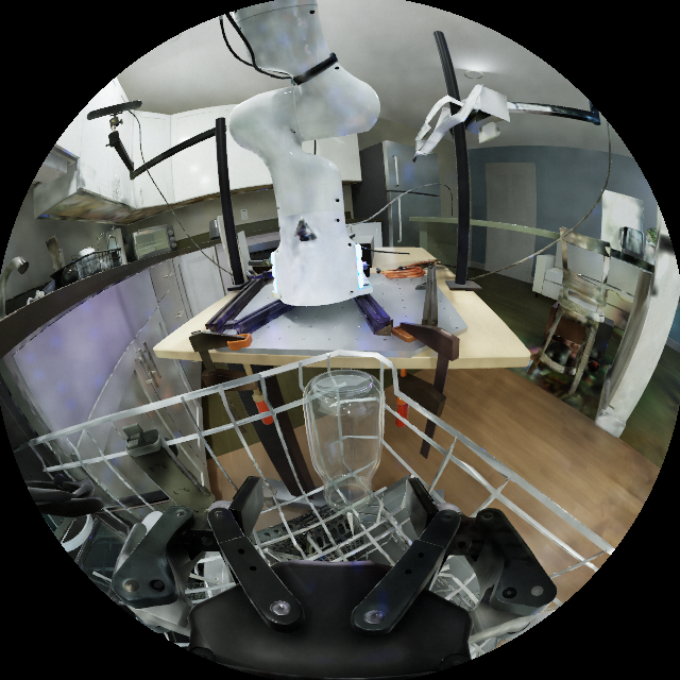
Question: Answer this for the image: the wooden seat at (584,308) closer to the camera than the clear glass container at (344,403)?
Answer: nope

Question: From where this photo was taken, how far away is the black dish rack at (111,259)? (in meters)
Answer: 0.767 meters

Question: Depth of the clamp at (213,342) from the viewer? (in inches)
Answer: 13.2 inches

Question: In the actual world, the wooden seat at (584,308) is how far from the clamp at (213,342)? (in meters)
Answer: 1.651 meters

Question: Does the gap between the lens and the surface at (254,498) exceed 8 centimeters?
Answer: yep

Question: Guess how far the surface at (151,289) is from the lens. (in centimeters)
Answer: 75.5 centimeters

